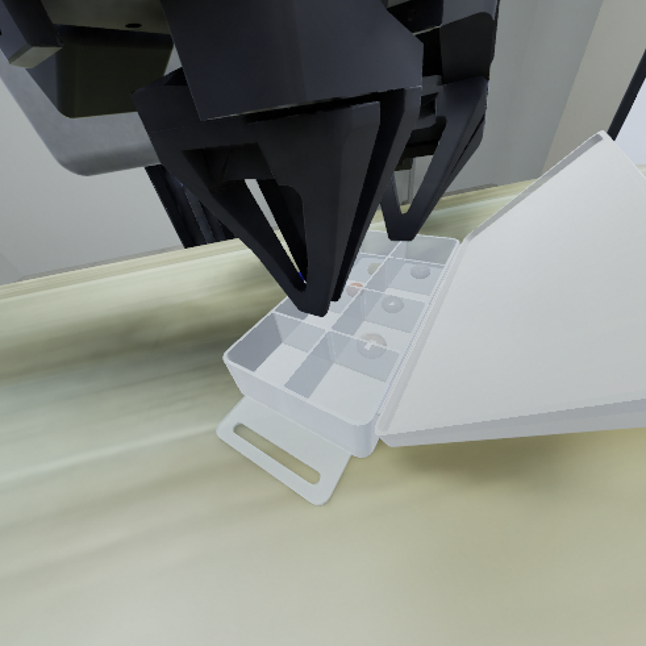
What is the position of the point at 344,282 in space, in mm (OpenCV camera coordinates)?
(9, -18, 115)

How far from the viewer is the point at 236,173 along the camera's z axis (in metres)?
0.080

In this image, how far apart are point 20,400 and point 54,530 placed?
0.083 m

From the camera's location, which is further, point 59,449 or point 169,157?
point 59,449

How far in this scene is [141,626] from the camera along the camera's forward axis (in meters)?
0.067

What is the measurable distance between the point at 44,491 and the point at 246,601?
86mm

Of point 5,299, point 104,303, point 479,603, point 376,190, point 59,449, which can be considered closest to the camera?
point 479,603

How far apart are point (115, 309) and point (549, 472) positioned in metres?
0.246

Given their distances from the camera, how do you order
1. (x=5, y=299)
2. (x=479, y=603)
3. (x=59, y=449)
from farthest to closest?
(x=5, y=299), (x=59, y=449), (x=479, y=603)

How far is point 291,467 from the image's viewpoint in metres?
0.091

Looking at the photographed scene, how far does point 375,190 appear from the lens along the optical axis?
0.282 ft

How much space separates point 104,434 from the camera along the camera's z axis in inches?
4.33

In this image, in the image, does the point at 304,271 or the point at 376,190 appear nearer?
the point at 376,190

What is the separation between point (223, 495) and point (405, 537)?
0.057 metres

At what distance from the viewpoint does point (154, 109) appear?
7.0cm

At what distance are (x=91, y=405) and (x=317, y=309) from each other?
0.375 feet

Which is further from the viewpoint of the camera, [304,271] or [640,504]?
[304,271]

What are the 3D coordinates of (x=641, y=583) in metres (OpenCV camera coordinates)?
(0.074, 0.060, 0.061)

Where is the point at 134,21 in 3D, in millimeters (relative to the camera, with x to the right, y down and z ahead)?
(-47, -75, 64)

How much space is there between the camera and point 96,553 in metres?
0.079

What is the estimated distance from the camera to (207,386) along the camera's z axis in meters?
0.123

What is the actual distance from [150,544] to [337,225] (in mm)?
108

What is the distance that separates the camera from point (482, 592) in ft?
0.208
